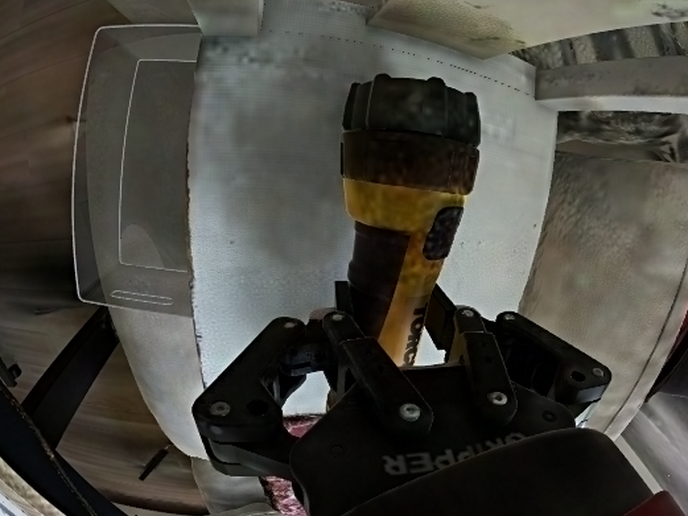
<question>Measure the straight-line distance from pixel [347, 231] to pixel [322, 451]. In centimetres, please.</question>
<answer>Around 14.0 centimetres</answer>
<question>Measure the straight-line distance from pixel [412, 81] to pixel [374, 305]. In centimetres, please.</question>
<answer>Around 9.6 centimetres</answer>
<question>Measure the straight-line distance from pixel [403, 425] to pixel [27, 192]. In centimetres, please.</question>
<answer>Around 121.8 centimetres</answer>
<question>closer to camera: pixel [27, 192] or pixel [412, 81]?</question>
<answer>Pixel [412, 81]</answer>
<question>Is pixel [374, 305] located more distant from the camera compared to pixel [37, 136]? (yes/no)</question>
<answer>No</answer>
<question>Compared to pixel [322, 451], how much farther from the lens is pixel [347, 231] (centimetres)?</question>
<answer>Around 12.6 centimetres</answer>
<question>What's the range from the camera to pixel [403, 425] (centimetres)?</question>
<answer>Around 6.6 centimetres</answer>
